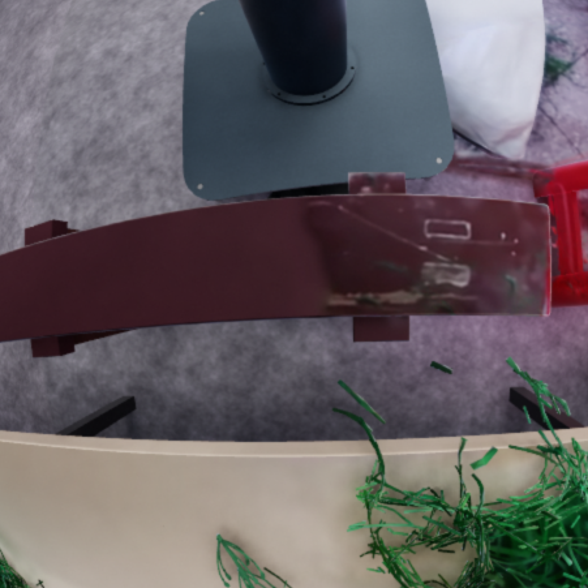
The distance between the lens and the dark maroon bench at pixel (202, 267) is 0.457 metres.
The camera sees the green plant stem at pixel (241, 571) at a depth of 0.174 metres.
The point at (395, 236) appears at a camera distance of 0.424 metres.
Between the point at (505, 237) and the point at (280, 489), the lens is nearest to the point at (280, 489).
Seen from the camera, the point at (342, 496) lies at a depth of 0.177 metres.
Relative to the camera, the point at (245, 136) sits at a depth of 0.721 metres.
The actual distance between the dark maroon bench at pixel (202, 267) and the green plant stem at pixel (241, 571) is close to 0.347 metres.
